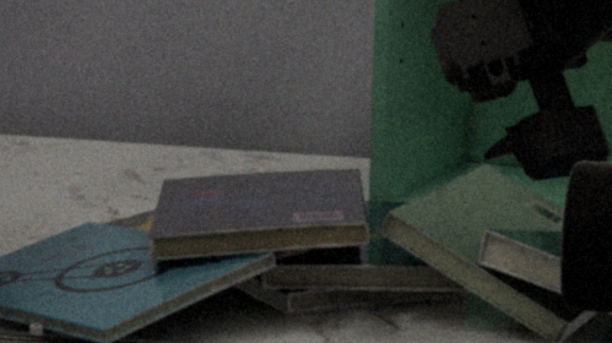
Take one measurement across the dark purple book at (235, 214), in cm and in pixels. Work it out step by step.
Actual size: about 15.2 cm
Edge pixels: (152, 220), (365, 205)
Size in the image = sqrt((365 - 152)^2 + (220 - 205)^2) = 214 px
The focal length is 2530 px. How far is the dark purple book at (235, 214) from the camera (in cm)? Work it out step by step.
Depth = focal length * actual size / size in the image = 2530 * 15.2 / 214 = 179.7 cm
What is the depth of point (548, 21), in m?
1.665
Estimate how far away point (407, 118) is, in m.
2.092
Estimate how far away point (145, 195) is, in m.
2.204
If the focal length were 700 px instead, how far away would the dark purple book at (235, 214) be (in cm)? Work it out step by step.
Depth = focal length * actual size / size in the image = 700 * 15.2 / 214 = 49.7 cm
